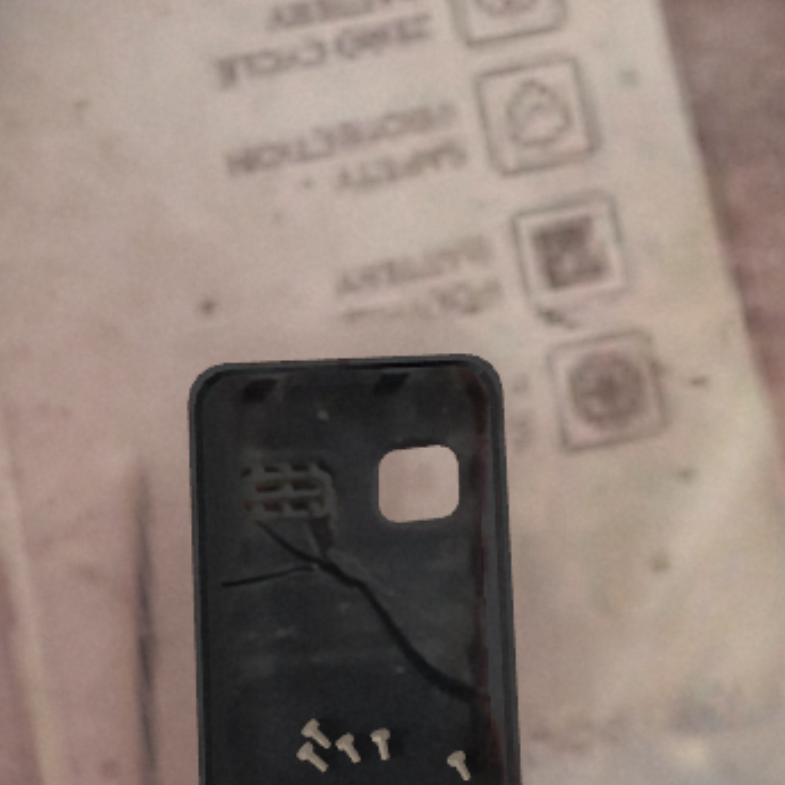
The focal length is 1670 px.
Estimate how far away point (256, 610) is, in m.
0.26
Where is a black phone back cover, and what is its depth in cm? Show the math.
Pixel: (297, 510)
Opposite edges: (199, 745), (520, 735)
Span in the image = √((520 − 199)² + (745 − 735)²) = 321 px
Physical span ≈ 5.0 cm
Depth = focal length × physical span ÷ span in the image = 1670 × 5.0 ÷ 321 = 26.0 cm
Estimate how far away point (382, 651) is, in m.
0.26
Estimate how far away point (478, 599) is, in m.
0.26
